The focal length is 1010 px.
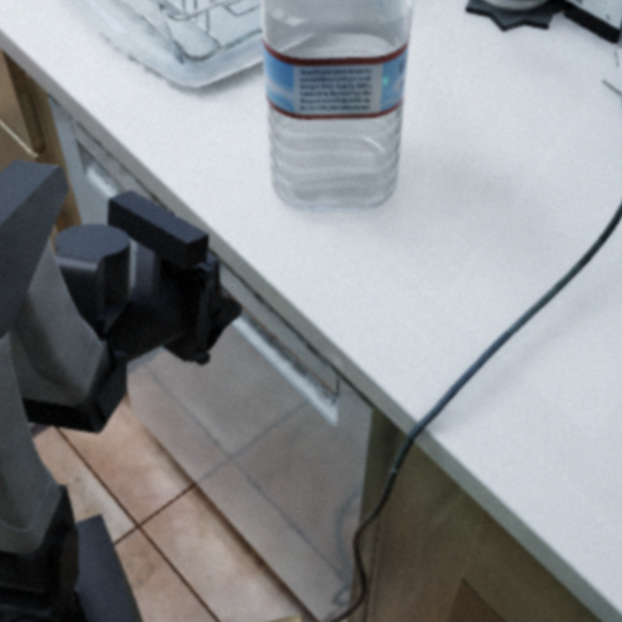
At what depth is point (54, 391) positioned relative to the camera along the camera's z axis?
71.3cm

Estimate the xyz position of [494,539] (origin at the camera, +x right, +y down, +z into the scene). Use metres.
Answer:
(0.176, 0.220, 0.957)

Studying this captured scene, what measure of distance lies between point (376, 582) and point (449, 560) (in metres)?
0.287

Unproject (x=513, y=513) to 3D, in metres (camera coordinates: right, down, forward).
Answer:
(0.174, 0.174, 0.853)

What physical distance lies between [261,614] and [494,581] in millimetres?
841

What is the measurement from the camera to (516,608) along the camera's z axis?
1.006 m

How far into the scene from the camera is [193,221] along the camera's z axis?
106.7 centimetres

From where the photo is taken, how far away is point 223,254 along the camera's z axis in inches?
41.43

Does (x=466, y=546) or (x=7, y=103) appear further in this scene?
(x=7, y=103)

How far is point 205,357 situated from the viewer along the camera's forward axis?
90.1 cm

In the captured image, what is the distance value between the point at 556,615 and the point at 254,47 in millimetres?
706

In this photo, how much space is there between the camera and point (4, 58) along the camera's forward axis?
1.324 m

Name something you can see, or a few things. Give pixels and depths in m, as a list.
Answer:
- large clear water jug (336, 23): 0.856 m

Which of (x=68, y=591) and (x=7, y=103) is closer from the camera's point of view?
(x=68, y=591)

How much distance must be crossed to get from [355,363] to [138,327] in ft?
0.708

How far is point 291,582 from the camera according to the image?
1657 millimetres

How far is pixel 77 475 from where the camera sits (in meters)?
1.925

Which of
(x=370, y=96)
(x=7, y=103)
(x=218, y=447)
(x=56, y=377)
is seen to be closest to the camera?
(x=56, y=377)
